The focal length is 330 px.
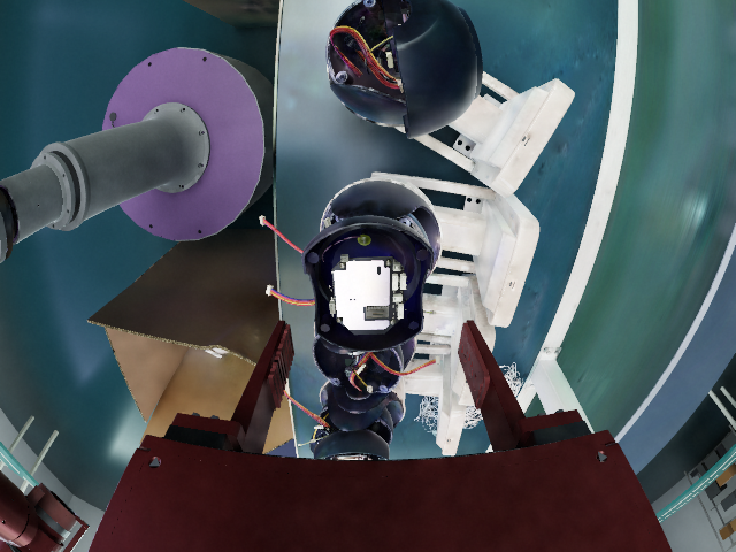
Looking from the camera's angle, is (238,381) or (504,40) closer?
(504,40)

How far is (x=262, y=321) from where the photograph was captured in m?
0.682

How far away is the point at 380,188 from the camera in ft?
0.877

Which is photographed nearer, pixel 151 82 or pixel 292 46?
pixel 292 46

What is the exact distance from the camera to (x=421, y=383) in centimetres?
45.5

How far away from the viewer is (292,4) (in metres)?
0.278

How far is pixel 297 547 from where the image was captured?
0.060m

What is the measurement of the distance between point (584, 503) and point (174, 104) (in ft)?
3.217

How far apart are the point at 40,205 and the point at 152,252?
1.026 m

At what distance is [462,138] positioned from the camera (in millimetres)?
349

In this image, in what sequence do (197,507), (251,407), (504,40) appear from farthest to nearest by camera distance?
(504,40)
(251,407)
(197,507)

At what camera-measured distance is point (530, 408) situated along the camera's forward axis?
23.55 inches

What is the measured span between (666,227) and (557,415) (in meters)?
0.557

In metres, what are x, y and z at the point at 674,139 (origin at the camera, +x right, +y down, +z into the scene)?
(0.486, -0.216, 0.332)

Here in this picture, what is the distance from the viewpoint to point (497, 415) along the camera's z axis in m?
0.119

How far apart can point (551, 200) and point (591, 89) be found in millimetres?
167

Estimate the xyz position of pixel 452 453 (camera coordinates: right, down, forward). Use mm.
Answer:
(114, 239, 391)
